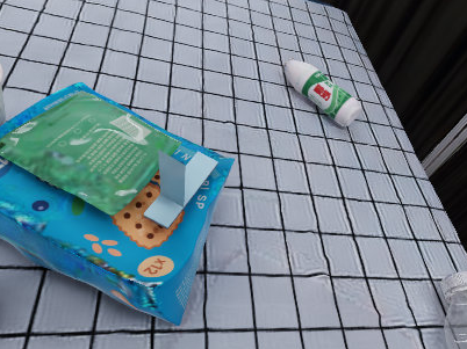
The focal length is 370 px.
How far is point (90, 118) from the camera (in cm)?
28.4
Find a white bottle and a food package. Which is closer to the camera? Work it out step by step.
White bottle: at (346, 103), depth: about 45.9 cm
Food package: at (101, 174), depth: about 25.9 cm
Depths: 25.9 < 45.9
Answer: food package
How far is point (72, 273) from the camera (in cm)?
24.3
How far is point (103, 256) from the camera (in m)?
0.235
